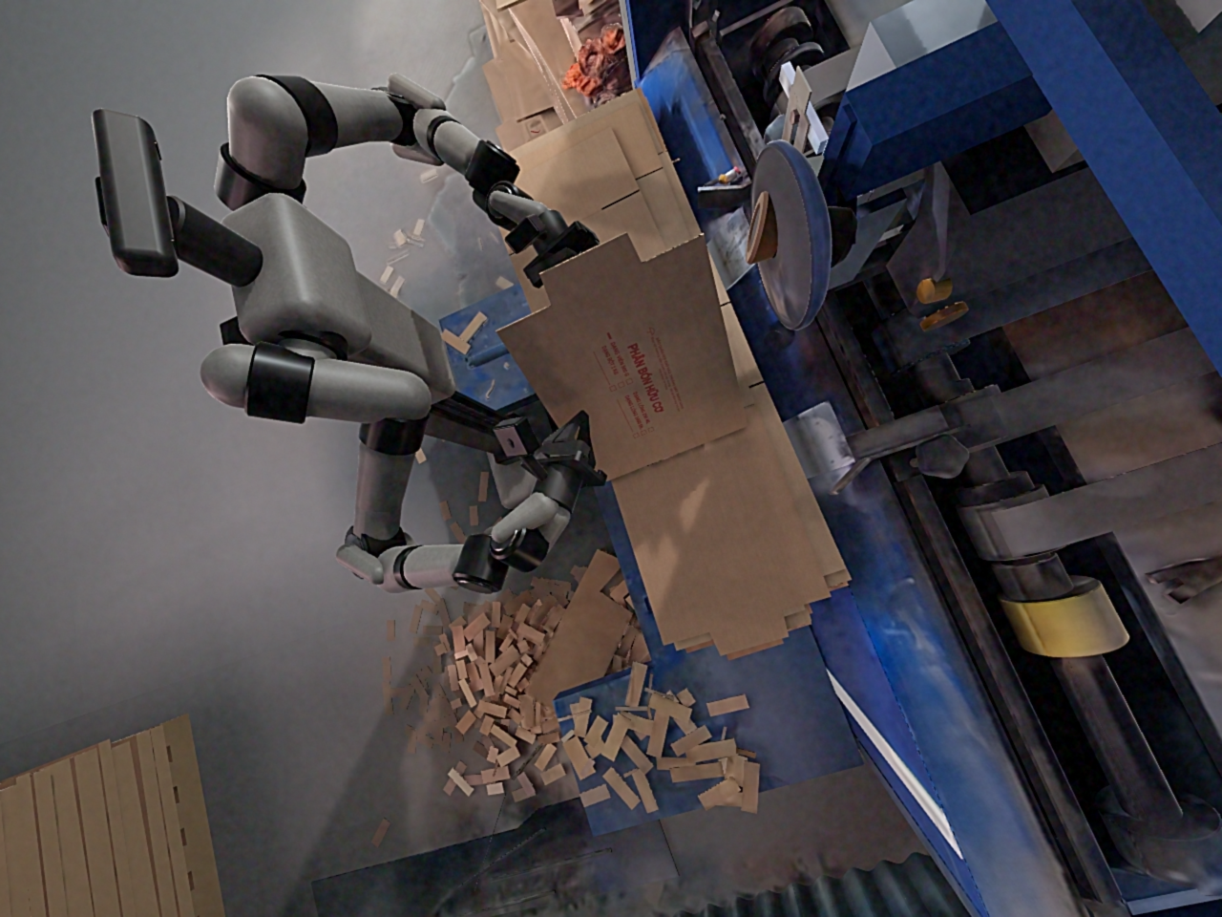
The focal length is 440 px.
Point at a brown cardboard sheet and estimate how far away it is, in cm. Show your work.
Location: (686, 533)
Opposite edges: (681, 452), (757, 645)
Apparent size = √((757 − 681)² + (645 − 452)²) = 207 px
True size ≈ 32.6 cm
Depth = focal length × true size ÷ apparent size = 440 × 32.6 ÷ 207 = 69.3 cm
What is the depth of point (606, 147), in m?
0.840
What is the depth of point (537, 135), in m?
1.916
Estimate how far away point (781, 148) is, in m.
0.354
